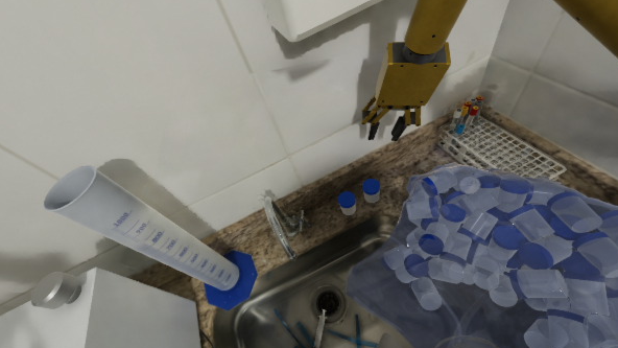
distance the chrome tap located at <288, 252> and the graduated cylinder located at <141, 231>
[A] 248 millimetres [B] 539 millimetres
-> A
Is the chrome tap located at <288, 252> more distant from the camera than 800 millimetres?
[A] No [B] Yes
-> A
From the viewpoint of this shot, is the white tube rack located at <525, 152> under 480 millimetres away?
[A] Yes [B] No
-> B
Depth reading at the graduated cylinder located at <141, 231>?
[A] 183 millimetres [B] 725 millimetres [C] 365 millimetres [D] 1442 millimetres
-> C
Check whether point <168, 204> lies at a greater depth than point <369, 21>.
[A] Yes [B] No
-> A
Which is the more faraway one, point <71, 206> or point <514, 139>?
[A] point <71, 206> [B] point <514, 139>
-> B
So how far away from us is point <531, 41> in this picture?
[A] 543 millimetres [B] 134 millimetres [C] 270 millimetres [D] 67 millimetres
-> A
Distance of point <366, 137> from camera < 400 millimetres?
[A] No [B] Yes
-> A
